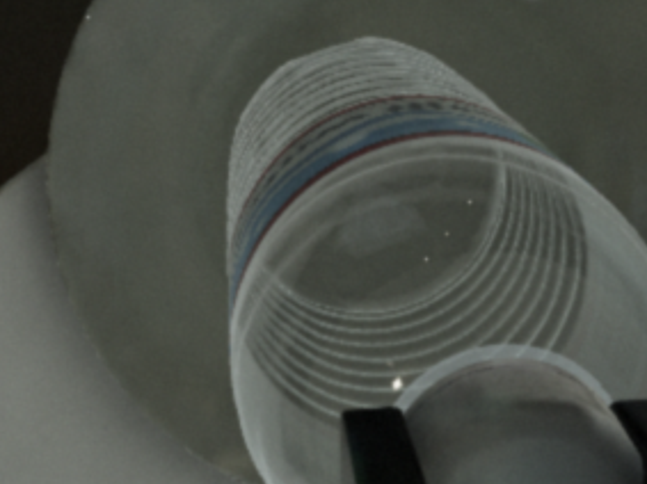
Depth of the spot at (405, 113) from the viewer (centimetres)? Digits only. 22.4
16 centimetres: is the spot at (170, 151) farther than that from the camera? yes
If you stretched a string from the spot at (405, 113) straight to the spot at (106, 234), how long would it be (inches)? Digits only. 5.3
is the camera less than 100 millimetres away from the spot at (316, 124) no
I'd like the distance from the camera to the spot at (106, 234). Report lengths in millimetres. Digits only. 341
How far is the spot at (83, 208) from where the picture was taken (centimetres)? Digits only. 33.8
